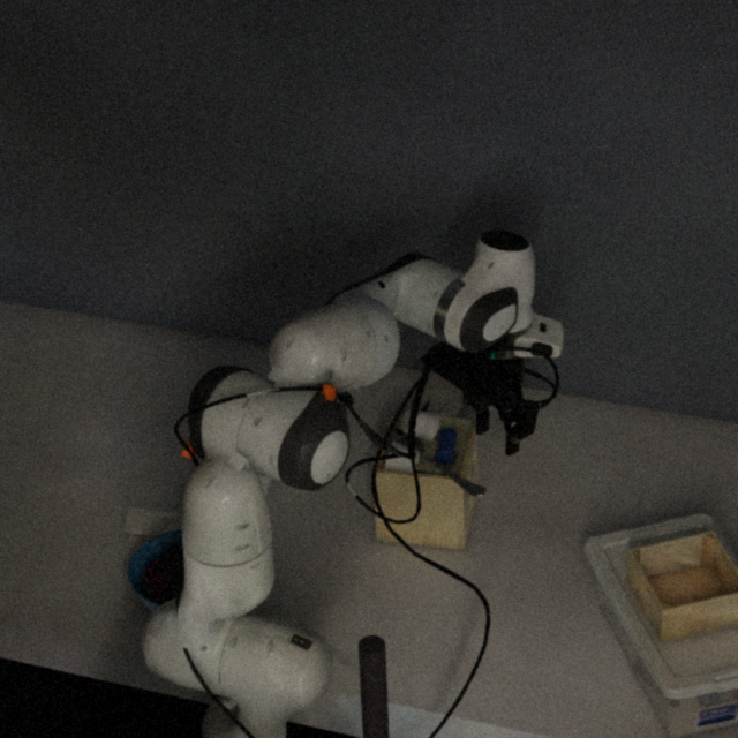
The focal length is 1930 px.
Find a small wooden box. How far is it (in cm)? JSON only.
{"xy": [694, 571], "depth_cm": 277.5}
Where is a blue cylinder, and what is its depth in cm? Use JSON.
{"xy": [443, 444], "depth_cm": 297.1}
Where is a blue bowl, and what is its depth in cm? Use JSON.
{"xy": [155, 546], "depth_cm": 296.2}
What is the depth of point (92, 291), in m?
3.519
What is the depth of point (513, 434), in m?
2.783
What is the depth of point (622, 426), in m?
3.237
